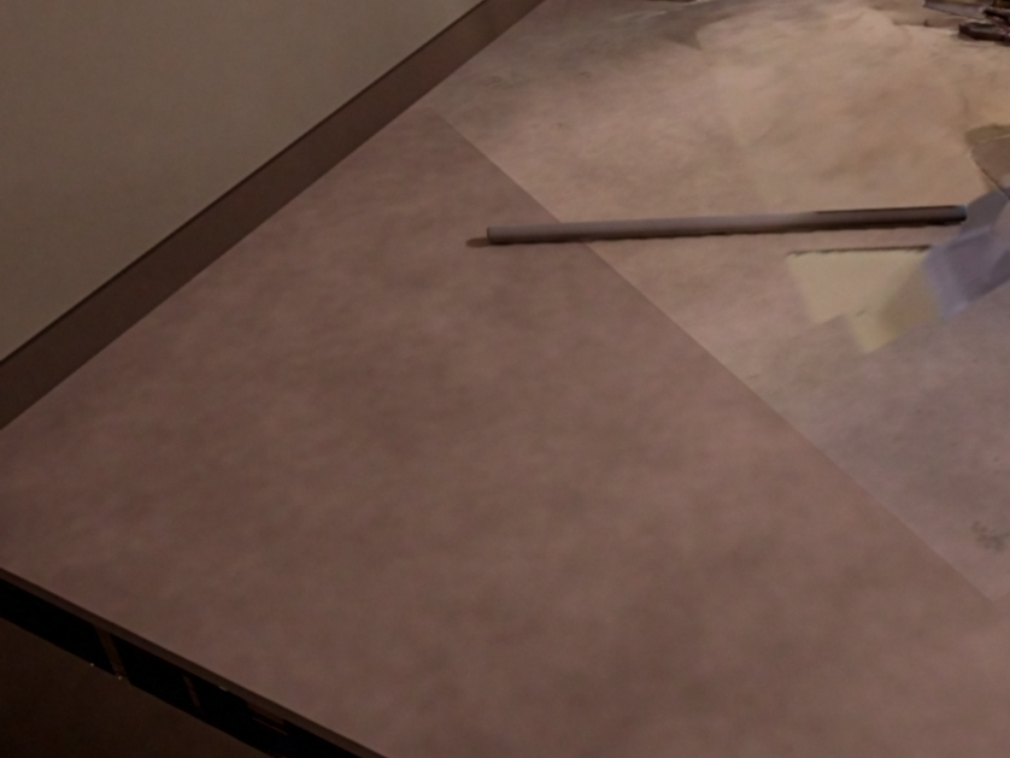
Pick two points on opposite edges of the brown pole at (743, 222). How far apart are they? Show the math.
Real span: about 75.8 cm
Edges: (487, 234), (966, 212)
Apparent span = sqrt((966 - 487)^2 + (234 - 212)^2) = 480 px
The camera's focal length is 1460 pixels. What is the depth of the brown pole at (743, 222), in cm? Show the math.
Depth = focal length * real span / apparent span = 1460 * 75.8 / 480 = 230.6 cm
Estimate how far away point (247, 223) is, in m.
2.450
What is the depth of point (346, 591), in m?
1.770
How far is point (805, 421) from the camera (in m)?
1.940
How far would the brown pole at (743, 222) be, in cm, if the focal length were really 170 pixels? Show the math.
Depth = focal length * real span / apparent span = 170 * 75.8 / 480 = 26.8 cm
